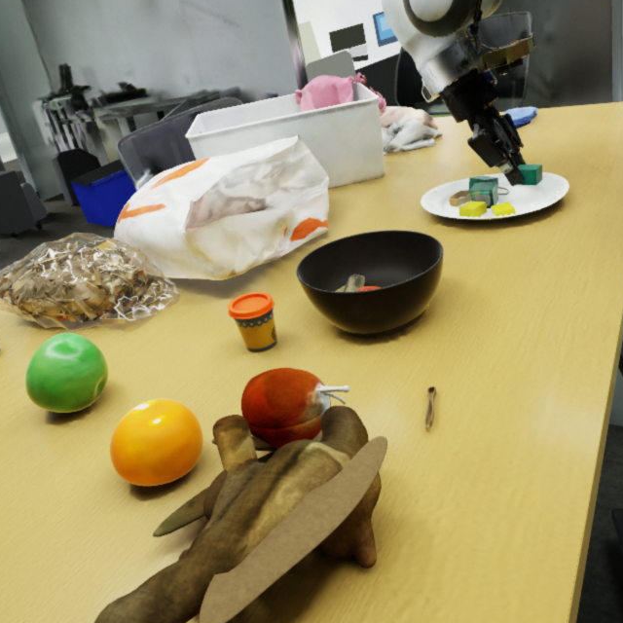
Roughly how much farther back than the spot at pixel (603, 451) is the spot at pixel (528, 148) (millimetres)? Answer in JSON. Answer: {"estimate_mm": 705}
Is distance camera to the spot at pixel (618, 111) smaller than 2000 mm? Answer in JSON. Answer: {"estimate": true}
Report the depth value at the black bowl at (412, 292). (in millimetres) Answer in JSON. Answer: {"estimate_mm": 648}
Check whether the distance from the camera to the spot at pixel (262, 620) exceeds 600 mm. Answer in JSON. Answer: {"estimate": false}
Find the real distance, not the image one, between the spot at pixel (618, 111) and the black bowl at (412, 292). (in millimetres) Answer in JSON. Answer: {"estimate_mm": 990}
What's the extra depth of the spot at pixel (600, 311) beyond the spot at pixel (470, 548) (millimetres)? Answer in JSON. Answer: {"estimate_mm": 217}
